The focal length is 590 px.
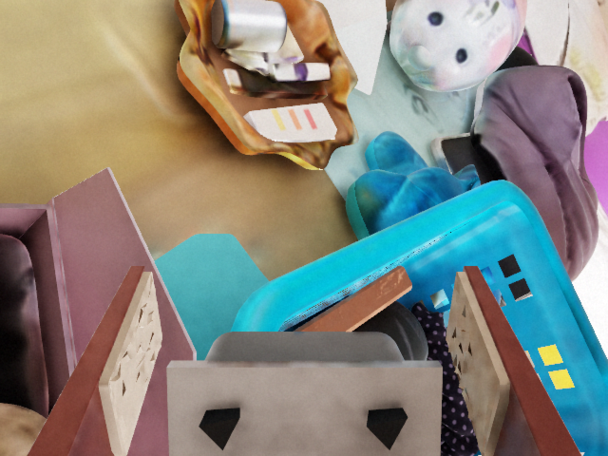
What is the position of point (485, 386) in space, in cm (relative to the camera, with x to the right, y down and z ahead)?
(3.8, 3.3, 12.3)

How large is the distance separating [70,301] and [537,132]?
50.0 centimetres

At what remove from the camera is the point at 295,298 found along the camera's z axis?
20.1cm

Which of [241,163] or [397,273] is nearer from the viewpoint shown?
[397,273]

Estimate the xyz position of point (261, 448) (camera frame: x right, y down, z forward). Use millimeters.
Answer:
(-4, 22, 59)

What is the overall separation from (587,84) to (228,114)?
1.44 metres

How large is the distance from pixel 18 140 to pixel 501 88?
1.565ft

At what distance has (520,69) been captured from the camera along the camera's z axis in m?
0.62

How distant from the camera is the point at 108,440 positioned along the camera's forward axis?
122 millimetres

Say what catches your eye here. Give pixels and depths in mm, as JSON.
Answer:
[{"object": "silver case", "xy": [235, 21], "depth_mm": 367}, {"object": "white rectangular block", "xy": [295, 127], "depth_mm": 396}]

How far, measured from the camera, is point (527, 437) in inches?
4.19

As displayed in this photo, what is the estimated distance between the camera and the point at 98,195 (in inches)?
8.50

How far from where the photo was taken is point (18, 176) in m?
0.29

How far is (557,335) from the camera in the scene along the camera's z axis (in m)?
0.34

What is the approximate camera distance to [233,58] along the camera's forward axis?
395mm

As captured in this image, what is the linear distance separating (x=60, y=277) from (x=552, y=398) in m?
0.28

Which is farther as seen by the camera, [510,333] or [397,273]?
[397,273]

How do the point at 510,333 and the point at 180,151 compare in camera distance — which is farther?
the point at 180,151
